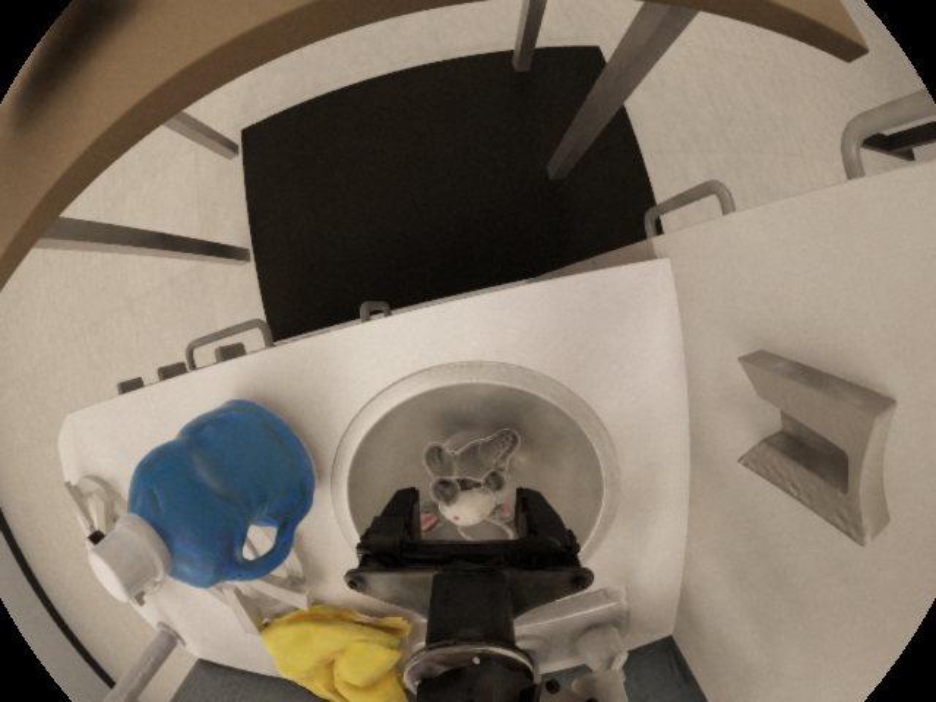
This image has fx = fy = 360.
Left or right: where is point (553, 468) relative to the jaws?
Easy: right.
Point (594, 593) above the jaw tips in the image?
No.
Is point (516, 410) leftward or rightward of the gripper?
For point (516, 410), it's right.
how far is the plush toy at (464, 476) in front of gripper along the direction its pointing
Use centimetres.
Close to 2.7 centimetres.
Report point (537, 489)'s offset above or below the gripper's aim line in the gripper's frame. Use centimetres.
Go 1.6 centimetres down.
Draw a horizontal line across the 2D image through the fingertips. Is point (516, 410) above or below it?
In the 2D image, point (516, 410) is above the fingertips.
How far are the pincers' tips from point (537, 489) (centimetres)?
6.5 centimetres away.
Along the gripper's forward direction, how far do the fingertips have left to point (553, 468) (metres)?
0.037 metres or so.
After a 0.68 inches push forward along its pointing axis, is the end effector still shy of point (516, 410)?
yes
